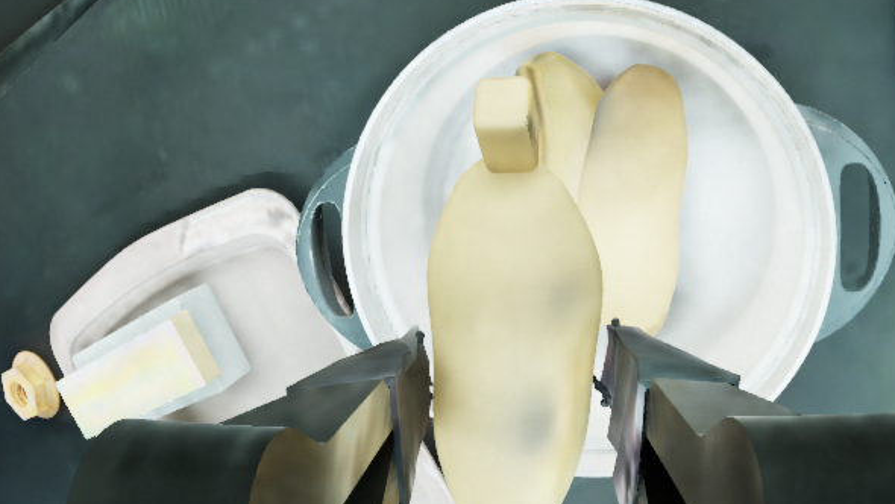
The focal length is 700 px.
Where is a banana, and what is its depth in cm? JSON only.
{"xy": [505, 390], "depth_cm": 11.5}
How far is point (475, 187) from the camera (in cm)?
10.9
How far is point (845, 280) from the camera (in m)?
0.203
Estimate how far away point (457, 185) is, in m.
0.111
